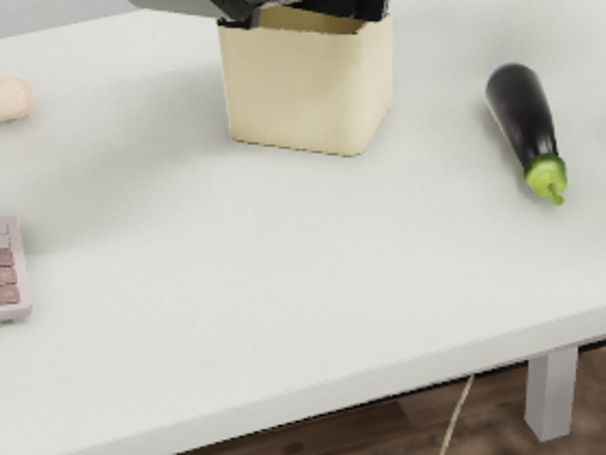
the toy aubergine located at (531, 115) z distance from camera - 850 mm.
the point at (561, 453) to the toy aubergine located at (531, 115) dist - 911 mm.
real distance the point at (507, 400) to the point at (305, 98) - 989 mm.
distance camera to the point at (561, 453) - 1635 mm.
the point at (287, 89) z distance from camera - 869 mm.
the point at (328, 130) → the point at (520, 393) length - 978 mm.
